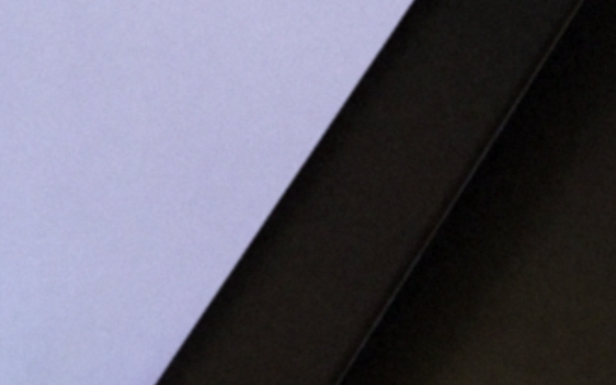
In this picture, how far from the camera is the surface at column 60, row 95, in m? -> About 0.139 metres.
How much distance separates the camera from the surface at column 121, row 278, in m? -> Close to 0.137 metres.
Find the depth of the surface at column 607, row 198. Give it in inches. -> Around 6.1 inches.
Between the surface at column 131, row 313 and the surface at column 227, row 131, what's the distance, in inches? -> About 1.1 inches apart.
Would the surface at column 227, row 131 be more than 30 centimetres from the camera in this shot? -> No.
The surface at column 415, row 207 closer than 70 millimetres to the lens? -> No.
